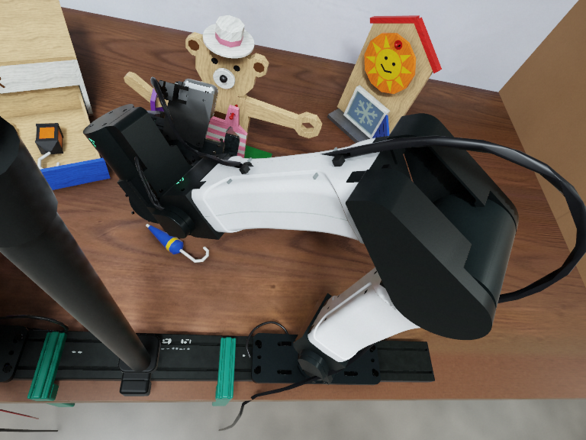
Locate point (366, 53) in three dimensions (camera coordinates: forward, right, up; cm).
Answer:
(74.5, 14.8, 33.5)

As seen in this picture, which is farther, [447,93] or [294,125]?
[447,93]

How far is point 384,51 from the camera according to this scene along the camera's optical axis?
0.716 metres

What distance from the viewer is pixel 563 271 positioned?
0.231m

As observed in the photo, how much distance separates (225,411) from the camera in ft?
3.866

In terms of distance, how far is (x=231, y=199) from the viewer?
12.50 inches

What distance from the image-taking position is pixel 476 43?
98.2cm

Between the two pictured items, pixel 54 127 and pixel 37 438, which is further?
pixel 37 438

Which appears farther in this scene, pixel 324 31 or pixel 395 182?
pixel 324 31

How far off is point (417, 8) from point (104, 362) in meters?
0.983

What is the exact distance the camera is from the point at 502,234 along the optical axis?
243 mm

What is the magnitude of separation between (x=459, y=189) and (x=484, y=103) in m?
0.976

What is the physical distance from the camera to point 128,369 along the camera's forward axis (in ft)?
1.619

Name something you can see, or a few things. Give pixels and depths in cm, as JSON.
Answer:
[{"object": "sun hat", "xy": [228, 37], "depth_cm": 50.2}, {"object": "umbrella", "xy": [169, 241], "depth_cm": 61.5}, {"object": "lantern", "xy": [44, 137], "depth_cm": 63.5}]

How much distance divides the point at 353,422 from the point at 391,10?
1.240m

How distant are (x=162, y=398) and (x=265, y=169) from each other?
0.399 meters

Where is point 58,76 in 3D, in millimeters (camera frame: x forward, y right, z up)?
(640, -405, 248)

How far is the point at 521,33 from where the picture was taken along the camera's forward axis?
0.963 metres
